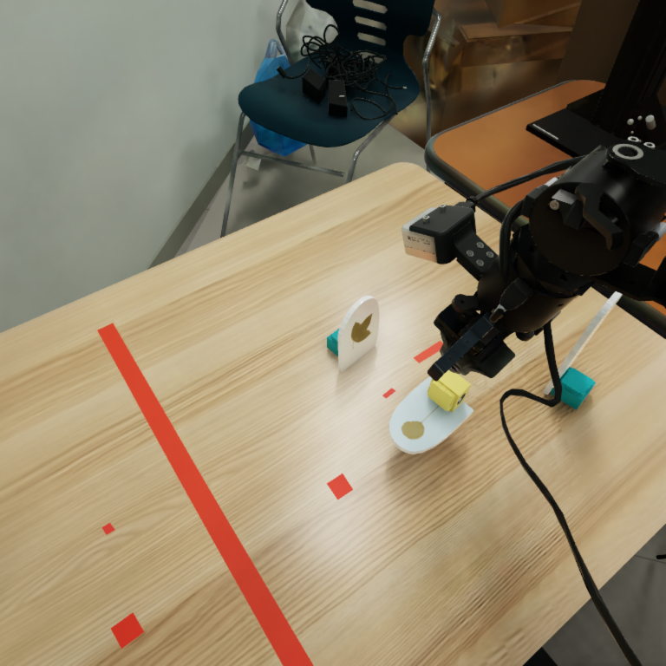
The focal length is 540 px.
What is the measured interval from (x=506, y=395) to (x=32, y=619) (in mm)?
432

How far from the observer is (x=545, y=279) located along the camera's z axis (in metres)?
0.33

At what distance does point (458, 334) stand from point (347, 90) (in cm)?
144.5

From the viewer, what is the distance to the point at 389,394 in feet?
1.95

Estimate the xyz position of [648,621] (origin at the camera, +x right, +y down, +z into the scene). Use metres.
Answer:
(0.662, 0.606, 1.126)

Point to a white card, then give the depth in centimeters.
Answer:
(439, 419), 52.5 centimeters

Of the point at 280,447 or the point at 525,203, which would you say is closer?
the point at 525,203

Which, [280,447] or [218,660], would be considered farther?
[280,447]

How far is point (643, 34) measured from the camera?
0.79 m

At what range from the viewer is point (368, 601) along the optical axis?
1.514 feet

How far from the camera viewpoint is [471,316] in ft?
1.29

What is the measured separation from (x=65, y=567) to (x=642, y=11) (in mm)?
1010

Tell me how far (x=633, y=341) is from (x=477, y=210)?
28.8 cm

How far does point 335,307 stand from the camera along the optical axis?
676 millimetres

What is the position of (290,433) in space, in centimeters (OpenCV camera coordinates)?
(-4.5, 10.5, 56.4)

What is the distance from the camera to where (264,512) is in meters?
0.51

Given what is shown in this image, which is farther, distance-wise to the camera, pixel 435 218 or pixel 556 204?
pixel 435 218

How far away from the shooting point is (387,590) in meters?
0.47
